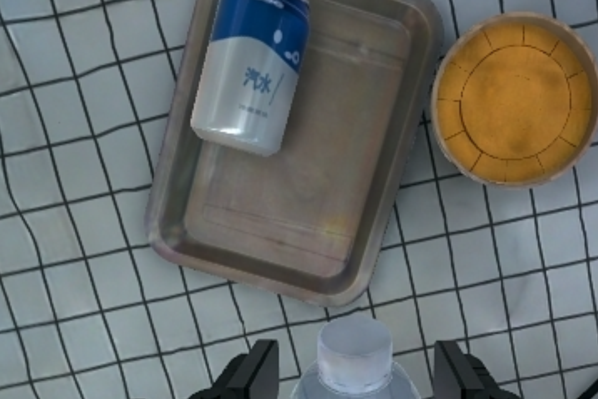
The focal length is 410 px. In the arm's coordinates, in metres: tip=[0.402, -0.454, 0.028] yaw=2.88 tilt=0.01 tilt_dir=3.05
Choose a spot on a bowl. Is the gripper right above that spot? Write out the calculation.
Bowl: at (583, 54)
Going straight down, the gripper lands at: (356, 360)
Gap right in the picture ≈ 0.153 m
Gap up in the picture ≈ 0.152 m
Picture right, in the arm's axes = (cos(yaw), sin(yaw)) = (cos(2.88), sin(2.88)) = (-0.966, 0.259)
Picture up, in the arm's axes = (-sin(yaw), cos(yaw)) = (-0.259, -0.966)
Move = gap right × picture right + gap up × picture up = 0.153 × (-0.966, 0.259) + 0.152 × (-0.259, -0.966) = (-0.187, -0.107) m
Target = tip + move = (0.402, -0.454) + (-0.187, -0.107) = (0.215, -0.561) m
Distance to move = √((-0.187)² + (-0.107)²) = 0.215 m
Lined up (within 0.02 m)? 0.215 ≥ 0.02, so no
